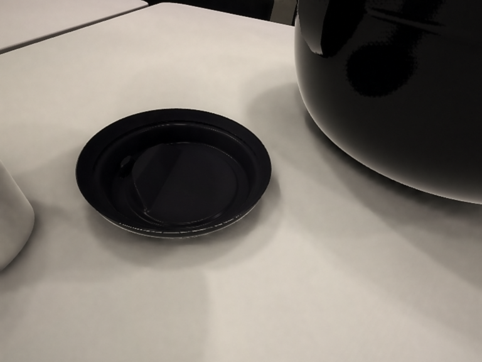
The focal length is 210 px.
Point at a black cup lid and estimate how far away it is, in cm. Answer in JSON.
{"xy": [140, 160], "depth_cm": 10.2}
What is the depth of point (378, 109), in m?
0.091
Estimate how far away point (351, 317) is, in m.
0.077
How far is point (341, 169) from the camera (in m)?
0.138
